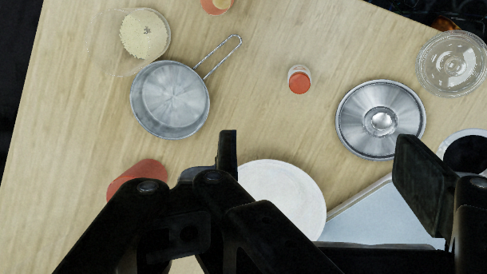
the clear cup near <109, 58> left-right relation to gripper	Left.
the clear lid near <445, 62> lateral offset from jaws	23.1 cm right.
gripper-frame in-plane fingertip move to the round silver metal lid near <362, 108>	14.1 cm right / 11.2 cm down.
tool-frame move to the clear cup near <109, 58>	20.4 cm left / 4.3 cm down / 36.7 cm forward.
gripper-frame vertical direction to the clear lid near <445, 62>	Down.
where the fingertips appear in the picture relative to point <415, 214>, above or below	Above.
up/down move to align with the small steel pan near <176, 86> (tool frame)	9.7 cm down.
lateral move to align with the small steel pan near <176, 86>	12.4 cm left.
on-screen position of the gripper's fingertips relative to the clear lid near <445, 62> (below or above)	Below.
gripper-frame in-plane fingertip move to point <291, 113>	4.8 cm right / 12.8 cm down.
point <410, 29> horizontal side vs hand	Right.
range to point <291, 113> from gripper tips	41.7 cm.
